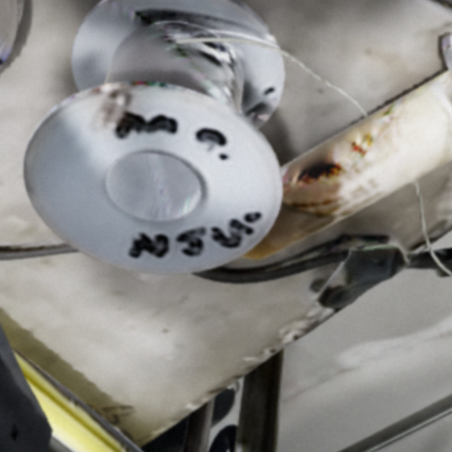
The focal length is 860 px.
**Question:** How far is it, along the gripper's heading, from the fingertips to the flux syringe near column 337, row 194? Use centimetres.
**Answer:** 4.8 centimetres.

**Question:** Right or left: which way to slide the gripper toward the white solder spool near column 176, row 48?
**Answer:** Left.

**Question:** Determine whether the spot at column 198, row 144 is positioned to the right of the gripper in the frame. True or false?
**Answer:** False.

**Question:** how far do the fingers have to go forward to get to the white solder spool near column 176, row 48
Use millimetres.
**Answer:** 56 millimetres.

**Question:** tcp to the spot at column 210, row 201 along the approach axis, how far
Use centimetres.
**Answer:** 2.8 centimetres.

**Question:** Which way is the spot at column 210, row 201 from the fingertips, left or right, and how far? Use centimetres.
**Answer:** Left 2.4 centimetres.

